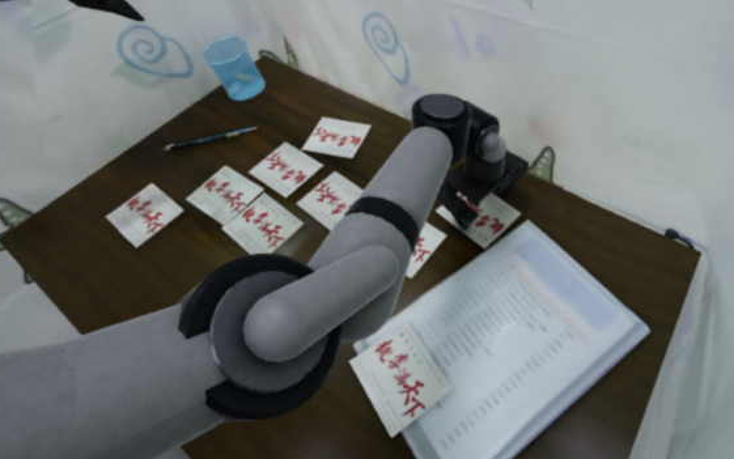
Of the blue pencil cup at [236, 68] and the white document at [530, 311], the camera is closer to the white document.
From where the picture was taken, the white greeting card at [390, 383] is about 0.54 meters away.
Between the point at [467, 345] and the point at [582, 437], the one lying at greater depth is the point at [467, 345].
